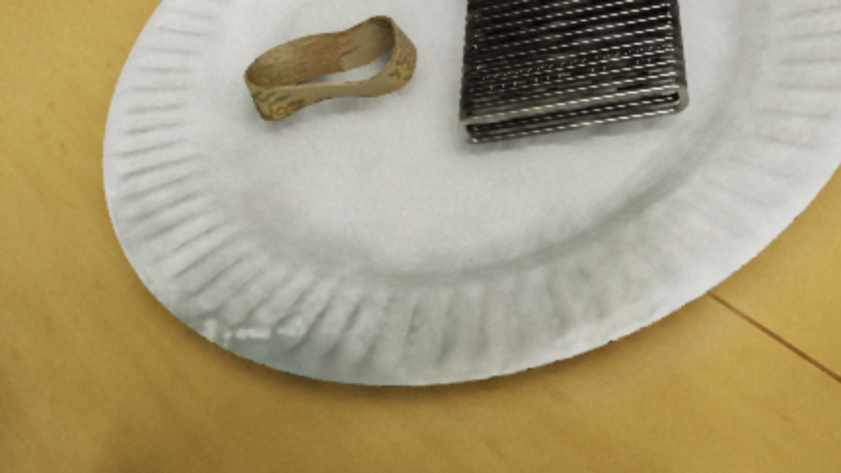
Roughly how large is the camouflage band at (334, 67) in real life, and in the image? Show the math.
Physical size ~ 5.0 cm
Edges: (249, 92), (414, 45)
Size in pixels = sqrt((414 - 249)**2 + (92 - 45)**2) = 172 px
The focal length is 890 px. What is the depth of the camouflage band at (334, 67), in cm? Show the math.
Distance = focal length * physical size / size in pixels = 890 * 5.0 / 172 = 25.9 cm
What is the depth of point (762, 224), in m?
0.195
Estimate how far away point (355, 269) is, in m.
0.234
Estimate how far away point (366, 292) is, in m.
0.221
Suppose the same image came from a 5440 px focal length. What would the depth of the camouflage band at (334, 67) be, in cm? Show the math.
Distance = focal length * physical size / size in pixels = 5440 * 5.0 / 172 = 158.1 cm
